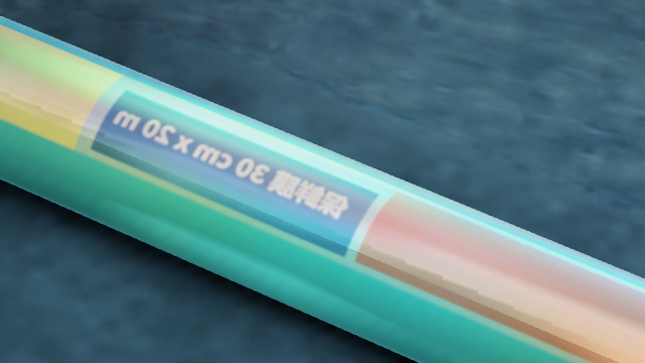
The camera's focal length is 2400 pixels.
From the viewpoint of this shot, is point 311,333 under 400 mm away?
no
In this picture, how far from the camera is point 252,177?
655 mm
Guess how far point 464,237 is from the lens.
636 mm
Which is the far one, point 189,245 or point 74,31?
point 74,31
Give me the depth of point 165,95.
677 mm
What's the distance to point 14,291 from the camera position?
676 mm
